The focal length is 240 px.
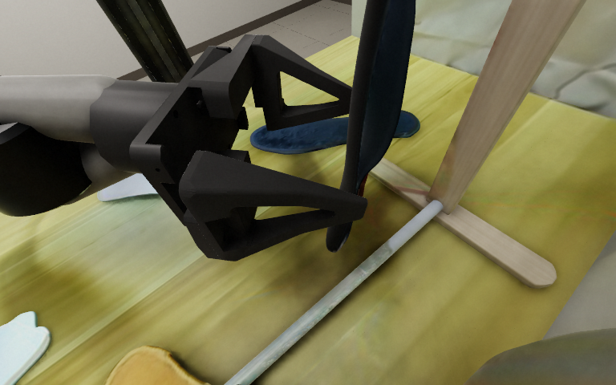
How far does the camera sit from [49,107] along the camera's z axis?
4.77 inches

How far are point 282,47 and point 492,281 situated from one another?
0.266 metres

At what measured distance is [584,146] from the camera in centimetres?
29.6

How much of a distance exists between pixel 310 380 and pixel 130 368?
0.163 m

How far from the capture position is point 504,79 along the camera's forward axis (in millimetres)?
150

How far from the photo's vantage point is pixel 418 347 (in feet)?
0.667

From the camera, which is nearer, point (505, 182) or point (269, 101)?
point (269, 101)

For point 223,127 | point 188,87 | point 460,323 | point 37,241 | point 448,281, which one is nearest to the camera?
point 188,87

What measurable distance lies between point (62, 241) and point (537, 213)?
22.97 inches

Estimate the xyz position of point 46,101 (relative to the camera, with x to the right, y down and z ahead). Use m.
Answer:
(-0.129, -0.045, 0.121)

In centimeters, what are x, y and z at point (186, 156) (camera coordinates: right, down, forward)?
(-6.5, -2.0, 13.0)

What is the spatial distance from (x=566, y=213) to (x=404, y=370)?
0.231 metres

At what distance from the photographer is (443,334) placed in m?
0.206

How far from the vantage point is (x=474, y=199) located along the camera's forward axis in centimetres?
27.6

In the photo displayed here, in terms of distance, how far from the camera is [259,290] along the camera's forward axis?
0.825 ft

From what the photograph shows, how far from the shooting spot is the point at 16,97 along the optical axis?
11.6 centimetres

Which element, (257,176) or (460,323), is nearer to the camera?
(257,176)

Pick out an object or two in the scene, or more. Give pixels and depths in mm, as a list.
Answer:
- dark insole [378, 76]: 89 mm
- wooden drying rack [509, 72]: 145 mm
